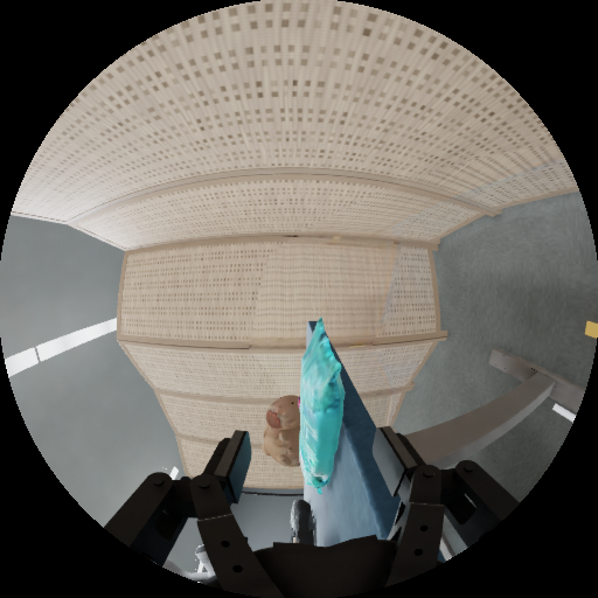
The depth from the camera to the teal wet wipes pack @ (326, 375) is 148 mm.
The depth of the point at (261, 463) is 1190 mm.
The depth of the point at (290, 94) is 192 mm.
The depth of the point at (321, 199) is 592 mm.
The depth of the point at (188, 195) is 509 mm.
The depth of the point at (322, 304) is 854 mm.
